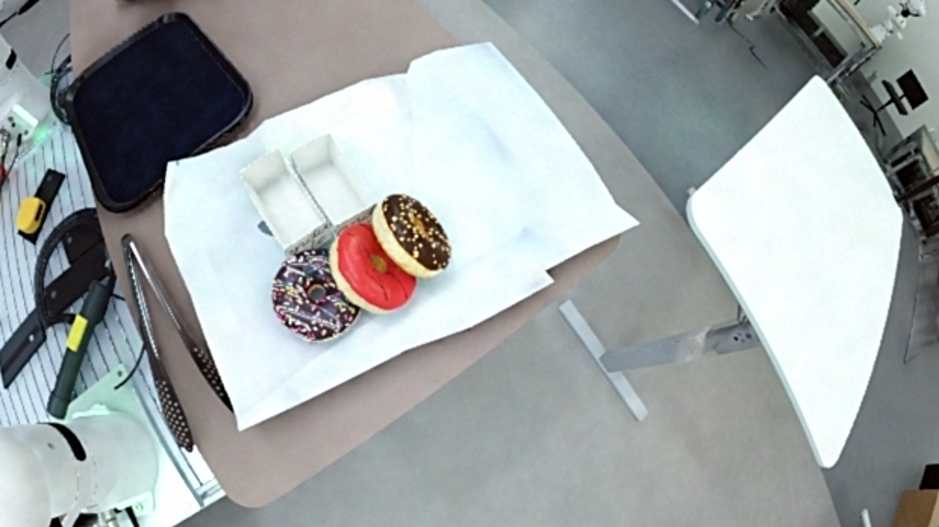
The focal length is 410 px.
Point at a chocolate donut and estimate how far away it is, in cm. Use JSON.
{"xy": [317, 323], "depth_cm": 38.8}
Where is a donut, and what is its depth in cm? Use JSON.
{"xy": [399, 238], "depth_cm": 38.4}
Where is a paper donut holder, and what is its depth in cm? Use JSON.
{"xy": [271, 179], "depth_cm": 45.5}
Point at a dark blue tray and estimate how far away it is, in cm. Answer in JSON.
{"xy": [135, 138], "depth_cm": 44.7}
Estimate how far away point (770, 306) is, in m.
0.592
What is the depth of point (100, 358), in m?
0.495
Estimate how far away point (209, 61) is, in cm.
50.0
